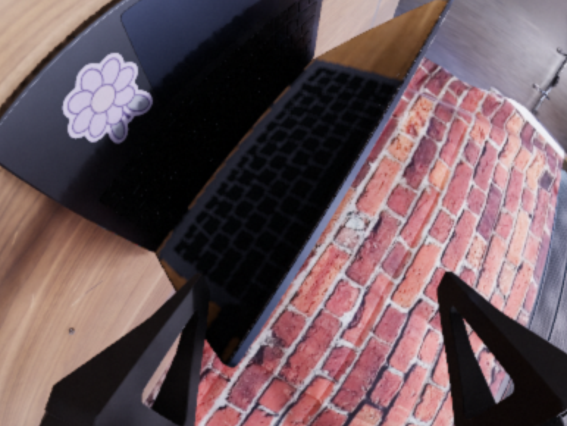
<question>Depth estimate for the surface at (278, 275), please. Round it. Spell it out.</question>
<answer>Eleven centimetres.</answer>
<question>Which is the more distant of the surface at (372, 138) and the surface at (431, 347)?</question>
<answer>The surface at (431, 347).</answer>
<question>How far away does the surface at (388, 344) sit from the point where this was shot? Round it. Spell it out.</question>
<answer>Sixty-four centimetres.</answer>
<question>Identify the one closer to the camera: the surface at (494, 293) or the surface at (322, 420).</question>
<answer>The surface at (322, 420).</answer>
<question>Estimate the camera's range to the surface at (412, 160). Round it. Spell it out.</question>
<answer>Seventy-eight centimetres.</answer>
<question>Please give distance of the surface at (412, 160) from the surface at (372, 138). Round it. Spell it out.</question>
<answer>Seventy-four centimetres.</answer>
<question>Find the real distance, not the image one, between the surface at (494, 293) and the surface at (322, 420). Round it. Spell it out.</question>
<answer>Fifty-eight centimetres.</answer>
